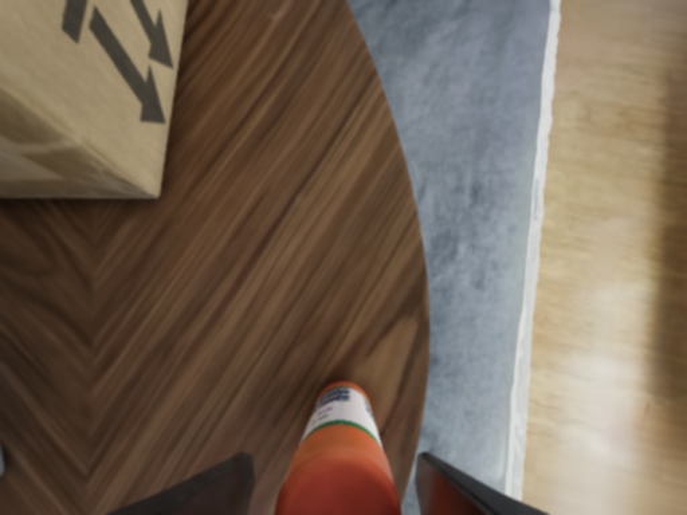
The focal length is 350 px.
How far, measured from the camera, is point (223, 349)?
18.1cm

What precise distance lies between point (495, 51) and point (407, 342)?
84.6cm

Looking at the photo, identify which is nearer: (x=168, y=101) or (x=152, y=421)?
(x=152, y=421)

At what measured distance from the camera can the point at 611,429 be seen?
3.399 ft

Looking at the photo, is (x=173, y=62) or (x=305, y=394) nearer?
(x=305, y=394)

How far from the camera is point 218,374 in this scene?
179 millimetres

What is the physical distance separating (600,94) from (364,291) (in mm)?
1539

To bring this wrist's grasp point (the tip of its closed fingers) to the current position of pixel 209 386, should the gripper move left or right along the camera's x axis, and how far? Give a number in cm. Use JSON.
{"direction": "left", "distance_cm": 6.5}

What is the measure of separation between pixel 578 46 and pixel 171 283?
1.688 meters

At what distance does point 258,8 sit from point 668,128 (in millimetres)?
1589

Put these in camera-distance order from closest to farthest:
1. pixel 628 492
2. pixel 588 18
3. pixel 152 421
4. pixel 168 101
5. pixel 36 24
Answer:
pixel 36 24 → pixel 152 421 → pixel 168 101 → pixel 628 492 → pixel 588 18

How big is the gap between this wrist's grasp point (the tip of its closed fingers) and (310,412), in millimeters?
83

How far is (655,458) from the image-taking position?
1017 millimetres

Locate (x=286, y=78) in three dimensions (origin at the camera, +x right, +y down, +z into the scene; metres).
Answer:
(-0.034, -0.107, 0.212)

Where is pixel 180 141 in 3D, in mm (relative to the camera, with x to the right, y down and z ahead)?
(-94, -67, 204)

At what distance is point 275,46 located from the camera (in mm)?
216

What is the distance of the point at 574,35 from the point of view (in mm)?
1326

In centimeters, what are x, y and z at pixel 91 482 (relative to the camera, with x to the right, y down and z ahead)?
(-12.0, 10.8, 16.9)

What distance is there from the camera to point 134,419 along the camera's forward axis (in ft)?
0.573

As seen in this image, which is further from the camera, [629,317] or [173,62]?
[629,317]

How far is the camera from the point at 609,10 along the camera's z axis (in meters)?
1.347

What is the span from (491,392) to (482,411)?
39 mm

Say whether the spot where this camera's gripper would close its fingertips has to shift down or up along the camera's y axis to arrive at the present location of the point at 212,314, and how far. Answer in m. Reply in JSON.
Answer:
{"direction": "up", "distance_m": 0.026}

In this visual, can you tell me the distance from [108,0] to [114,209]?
99 mm

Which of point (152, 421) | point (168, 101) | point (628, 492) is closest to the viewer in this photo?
point (152, 421)

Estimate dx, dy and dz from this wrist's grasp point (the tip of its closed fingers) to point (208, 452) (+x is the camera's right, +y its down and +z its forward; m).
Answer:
(-0.063, 0.038, 0.076)

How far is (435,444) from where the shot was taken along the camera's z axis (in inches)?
23.67
